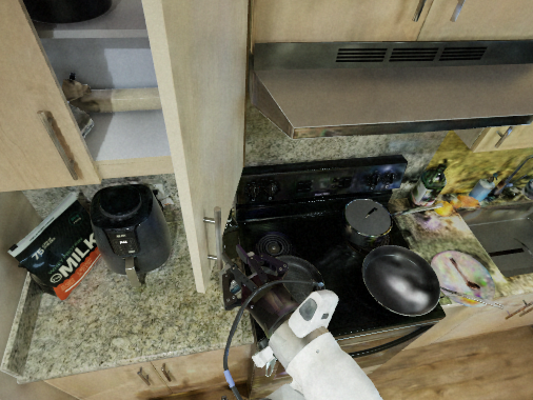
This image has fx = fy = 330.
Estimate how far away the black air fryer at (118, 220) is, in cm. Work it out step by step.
True size ≈ 27.3 cm
Edge pixels: (90, 221), (165, 219)
Size in the image = √((165 − 90)² + (221 − 219)²) = 75 px
Distance = focal length × true size ÷ size in the image = 330 × 27.3 ÷ 75 = 120.1 cm
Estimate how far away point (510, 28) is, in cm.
77.8
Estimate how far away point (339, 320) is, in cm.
126.6
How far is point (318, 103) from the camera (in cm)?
73.6
